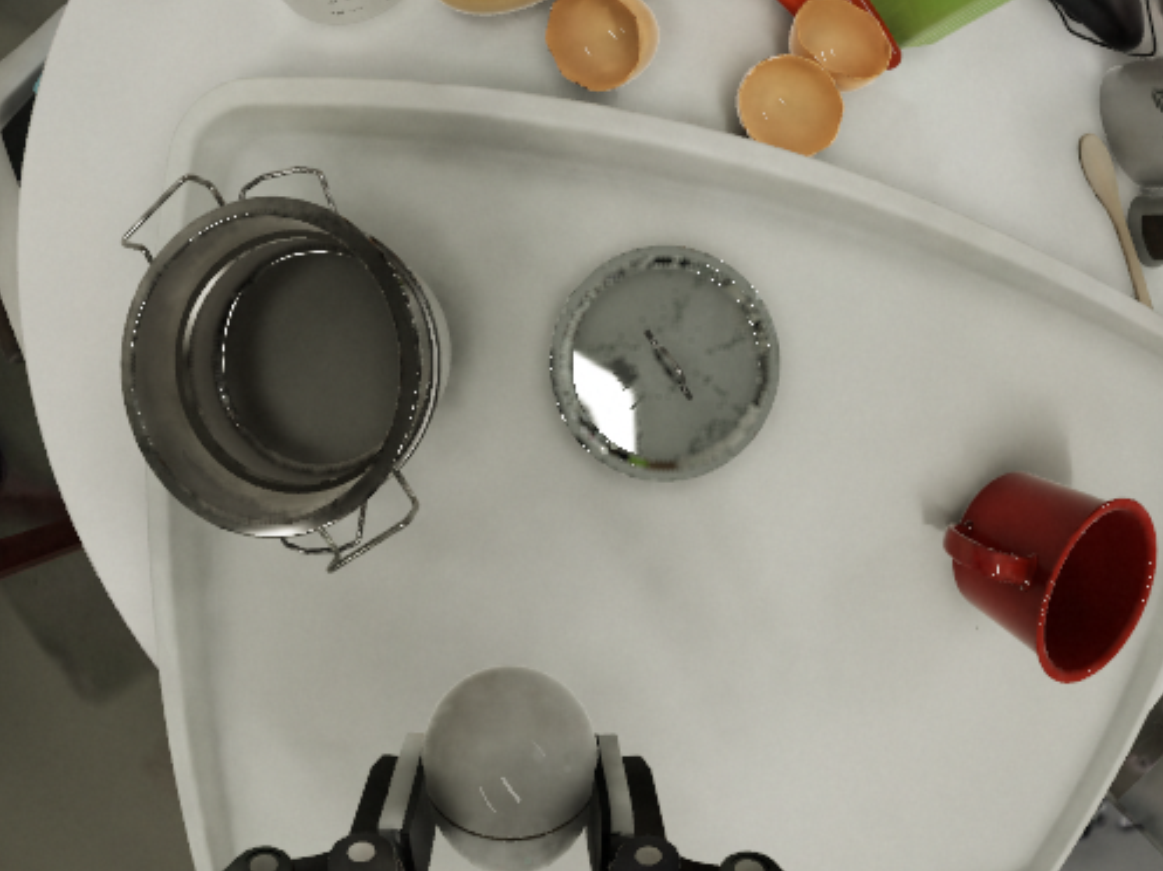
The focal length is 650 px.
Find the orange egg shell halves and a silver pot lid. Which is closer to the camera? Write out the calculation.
Orange egg shell halves: at (778, 108), depth ≈ 23.9 cm
Silver pot lid: at (691, 368), depth ≈ 26.5 cm
Comparison: 23.9 < 26.5
Closer: orange egg shell halves
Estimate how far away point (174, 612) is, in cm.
26.6
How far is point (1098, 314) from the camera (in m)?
0.25
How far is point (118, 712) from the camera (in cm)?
114.3
